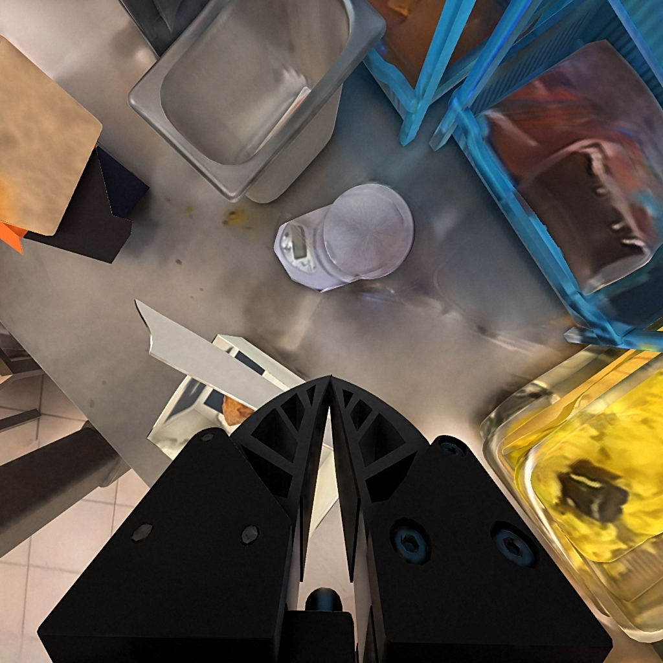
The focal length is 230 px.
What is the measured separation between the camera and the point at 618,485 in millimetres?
254

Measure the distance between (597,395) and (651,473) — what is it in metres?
0.132

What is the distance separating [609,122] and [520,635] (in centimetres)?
38.2

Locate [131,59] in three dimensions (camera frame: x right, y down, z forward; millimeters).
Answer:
(-225, -306, 262)

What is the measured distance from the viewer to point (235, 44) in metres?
0.192

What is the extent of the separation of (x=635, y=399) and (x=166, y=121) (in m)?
0.519

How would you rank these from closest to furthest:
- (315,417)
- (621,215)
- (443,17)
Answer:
1. (315,417)
2. (443,17)
3. (621,215)

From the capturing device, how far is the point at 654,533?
0.875 feet

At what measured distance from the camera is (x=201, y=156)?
17.8cm

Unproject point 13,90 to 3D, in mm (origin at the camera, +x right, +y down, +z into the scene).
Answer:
(-202, -153, 148)

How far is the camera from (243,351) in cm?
21.8

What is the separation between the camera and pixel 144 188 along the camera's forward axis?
26.6cm

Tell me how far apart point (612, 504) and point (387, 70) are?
49.8 centimetres

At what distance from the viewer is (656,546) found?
10.51 inches

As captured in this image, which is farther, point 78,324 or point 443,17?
point 78,324

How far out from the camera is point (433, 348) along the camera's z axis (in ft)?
0.933
